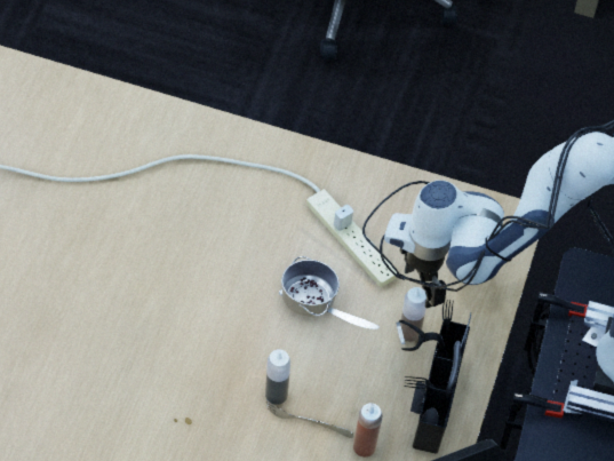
<question>How far from the camera would you say the steel fork at (331, 427) is in m? Round it.</question>
<answer>4.5</answer>
<question>I'm trying to tell which is farther from the camera, the squeeze bottle at (366, 445) or the point at (537, 0).</question>
<answer>point at (537, 0)</answer>
<question>Work out how far the silver pot at (293, 301) is from the camera's viewpoint. [m] Round it.</question>
<answer>4.6</answer>
<question>Check whether the point at (567, 2) lies at a greater depth than the point at (307, 415).</question>
<answer>yes</answer>
